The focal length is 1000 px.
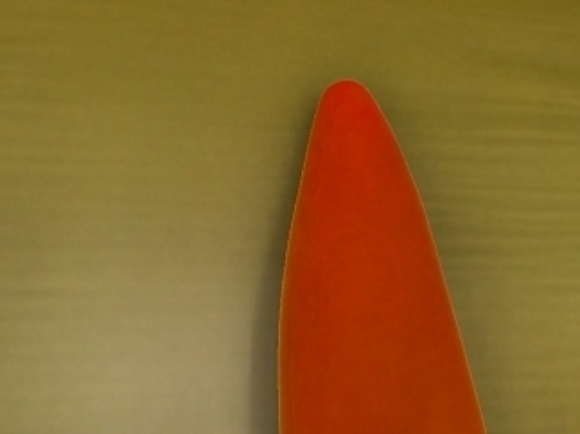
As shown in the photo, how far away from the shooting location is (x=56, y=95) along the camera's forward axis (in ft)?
0.580

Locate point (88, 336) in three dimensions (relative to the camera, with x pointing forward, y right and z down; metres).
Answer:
(0.165, -0.031, 0.018)

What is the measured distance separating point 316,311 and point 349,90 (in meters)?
0.046

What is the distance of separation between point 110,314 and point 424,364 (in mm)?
55

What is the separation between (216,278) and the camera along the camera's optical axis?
172 mm

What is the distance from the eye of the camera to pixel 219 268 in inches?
6.79

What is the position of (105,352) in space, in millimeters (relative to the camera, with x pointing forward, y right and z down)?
(164, -28, 21)

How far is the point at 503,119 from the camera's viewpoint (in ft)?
0.637

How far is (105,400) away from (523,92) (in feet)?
0.323

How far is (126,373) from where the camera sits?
16.4 centimetres

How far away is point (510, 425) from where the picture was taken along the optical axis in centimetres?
17.4

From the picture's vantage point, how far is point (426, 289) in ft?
0.478

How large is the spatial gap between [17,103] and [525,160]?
0.093m

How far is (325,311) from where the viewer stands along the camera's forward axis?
146 millimetres

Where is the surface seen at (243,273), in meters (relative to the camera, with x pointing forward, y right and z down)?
(0.173, -0.008, 0.009)

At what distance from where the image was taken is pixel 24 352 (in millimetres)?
162

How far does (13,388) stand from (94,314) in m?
0.016

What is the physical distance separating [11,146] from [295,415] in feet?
0.221
